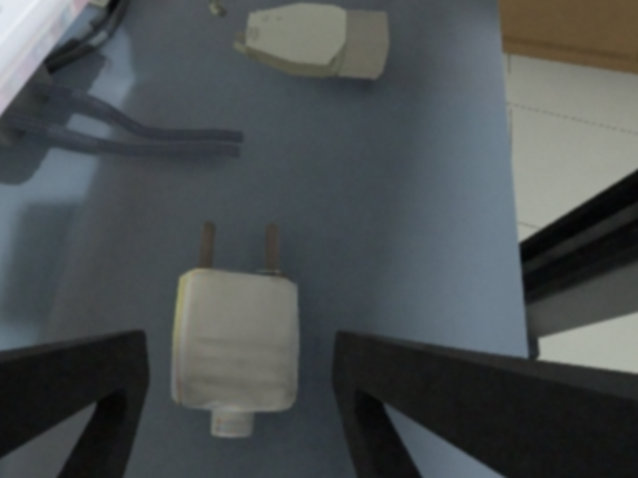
In this image, the depth of the spot at (338, 12) is roughly 15.1 cm.
From the viewpoint of this photo, the cream electrical plug at pixel (311, 42) is 14.0 cm away.
The spot at (520, 186) appears at a camera distance of 126.8 cm.
The difference in camera distance, the spot at (630, 0) minus the spot at (230, 427), is 146.6 cm.
From the lens, the spot at (261, 25) is about 14.0 cm away.
The picture puts the spot at (176, 351) at a depth of 6.8 cm.
